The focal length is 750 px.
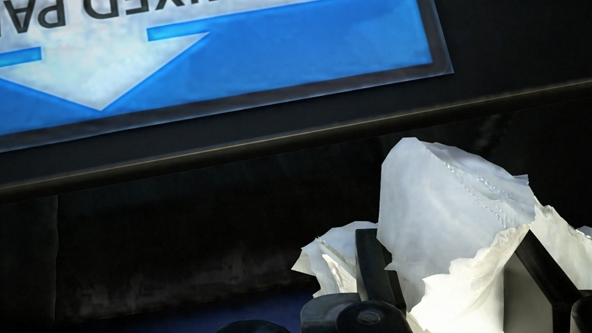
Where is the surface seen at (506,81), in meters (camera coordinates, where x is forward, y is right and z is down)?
(0.315, 0.088, -0.036)

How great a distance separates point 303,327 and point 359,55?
20.2 centimetres

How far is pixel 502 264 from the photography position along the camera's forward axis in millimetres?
147

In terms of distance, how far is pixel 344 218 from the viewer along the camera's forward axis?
28.36 inches

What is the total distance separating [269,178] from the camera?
73.1 centimetres

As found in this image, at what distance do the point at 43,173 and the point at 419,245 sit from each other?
0.205 meters

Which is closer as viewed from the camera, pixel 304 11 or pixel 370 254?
pixel 370 254

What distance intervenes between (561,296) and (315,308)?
4.4 centimetres

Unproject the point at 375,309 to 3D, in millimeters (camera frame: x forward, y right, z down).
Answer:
(127, 13, 24)

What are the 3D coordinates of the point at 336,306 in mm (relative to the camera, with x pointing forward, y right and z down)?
(138, 8, 26)

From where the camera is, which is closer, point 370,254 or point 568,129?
point 370,254

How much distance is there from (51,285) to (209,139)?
1.380 feet

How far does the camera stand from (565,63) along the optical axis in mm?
317

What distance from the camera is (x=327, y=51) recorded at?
318 millimetres

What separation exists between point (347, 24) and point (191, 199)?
0.434m

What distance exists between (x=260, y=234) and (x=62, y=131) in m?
0.420

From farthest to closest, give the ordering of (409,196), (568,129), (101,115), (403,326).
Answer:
(568,129) > (101,115) > (409,196) > (403,326)

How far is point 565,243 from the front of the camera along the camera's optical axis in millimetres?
197

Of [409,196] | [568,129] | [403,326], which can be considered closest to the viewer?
[403,326]

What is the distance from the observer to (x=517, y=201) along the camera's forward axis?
0.156m

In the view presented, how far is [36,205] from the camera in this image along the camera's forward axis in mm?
656

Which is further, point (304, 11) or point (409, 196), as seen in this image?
point (304, 11)

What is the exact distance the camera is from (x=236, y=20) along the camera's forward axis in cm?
32.4
